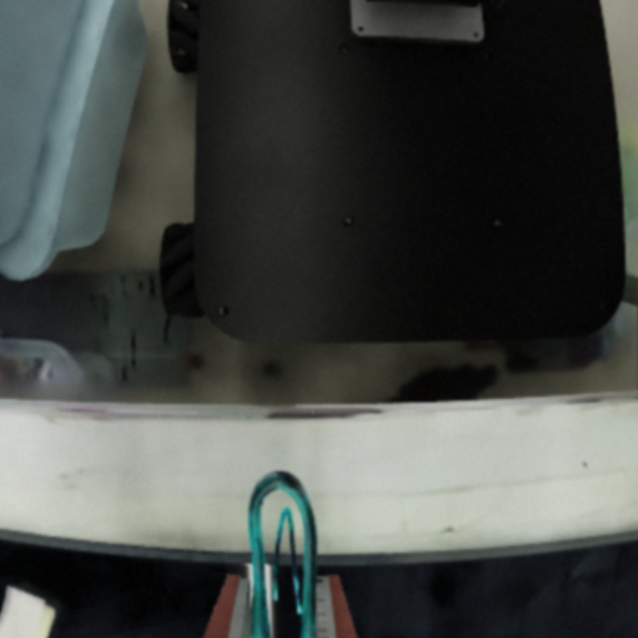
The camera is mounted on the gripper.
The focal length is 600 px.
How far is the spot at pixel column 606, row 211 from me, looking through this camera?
~71.4 cm.
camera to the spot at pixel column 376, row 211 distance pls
~70.2 cm.
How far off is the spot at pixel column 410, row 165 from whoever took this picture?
~70.1 cm.
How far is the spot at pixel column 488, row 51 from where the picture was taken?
~69.8 cm.
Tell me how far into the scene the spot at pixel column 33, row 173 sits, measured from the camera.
~65.8 cm.
